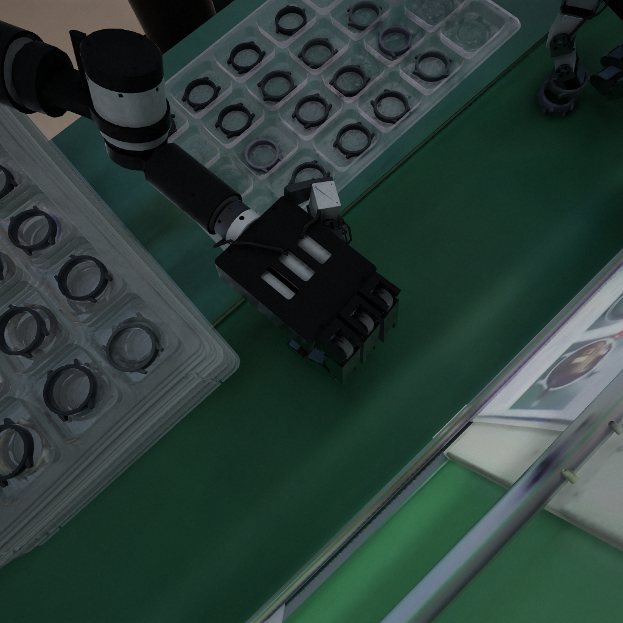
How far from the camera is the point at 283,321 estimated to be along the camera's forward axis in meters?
0.364

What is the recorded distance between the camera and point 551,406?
1.027 ft

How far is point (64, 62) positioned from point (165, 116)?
11.0 centimetres

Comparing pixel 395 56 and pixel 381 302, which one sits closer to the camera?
pixel 381 302

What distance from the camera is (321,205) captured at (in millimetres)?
392

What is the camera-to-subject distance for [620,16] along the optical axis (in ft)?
1.532

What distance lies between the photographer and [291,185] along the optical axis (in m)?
0.397

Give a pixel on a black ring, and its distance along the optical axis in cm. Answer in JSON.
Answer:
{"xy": [320, 42], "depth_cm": 62.9}

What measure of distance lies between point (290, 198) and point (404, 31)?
1.379 feet

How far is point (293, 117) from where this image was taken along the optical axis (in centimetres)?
60.1

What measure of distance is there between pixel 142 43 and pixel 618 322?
0.483 meters

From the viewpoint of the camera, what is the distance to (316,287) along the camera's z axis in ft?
1.234

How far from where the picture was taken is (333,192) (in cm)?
39.8

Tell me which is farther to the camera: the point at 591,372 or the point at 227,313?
the point at 227,313

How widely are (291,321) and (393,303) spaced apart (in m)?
0.104

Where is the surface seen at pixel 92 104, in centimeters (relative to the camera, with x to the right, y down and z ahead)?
(-20.5, -19.4, 37.8)

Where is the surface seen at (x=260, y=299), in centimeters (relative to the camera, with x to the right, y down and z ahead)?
(-4.6, -1.1, 36.8)

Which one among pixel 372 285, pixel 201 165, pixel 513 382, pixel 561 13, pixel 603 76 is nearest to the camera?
pixel 372 285
